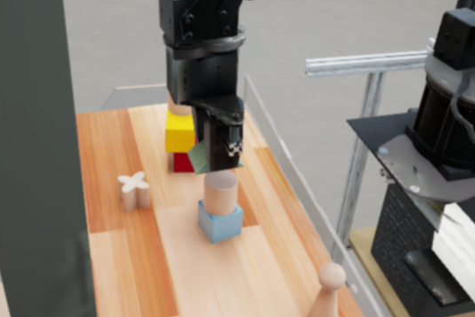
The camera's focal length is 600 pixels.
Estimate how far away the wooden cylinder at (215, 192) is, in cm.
51.2
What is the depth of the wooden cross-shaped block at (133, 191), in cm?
56.0
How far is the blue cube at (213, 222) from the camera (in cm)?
54.5
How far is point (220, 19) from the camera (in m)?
0.392
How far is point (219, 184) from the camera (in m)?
0.509
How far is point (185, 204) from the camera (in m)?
0.575
